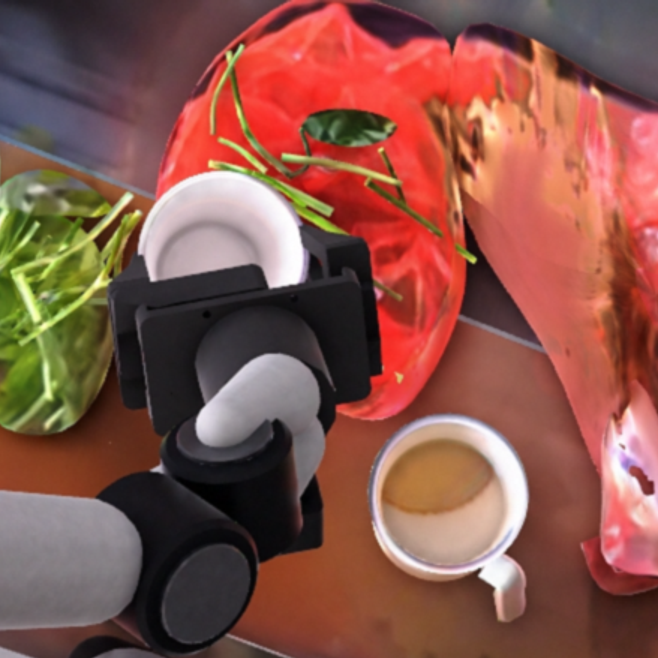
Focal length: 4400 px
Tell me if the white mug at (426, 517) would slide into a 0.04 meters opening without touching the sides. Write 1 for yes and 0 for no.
0

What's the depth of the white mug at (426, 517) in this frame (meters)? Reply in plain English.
From the look of it, the white mug at (426, 517) is 2.19 meters from the camera.

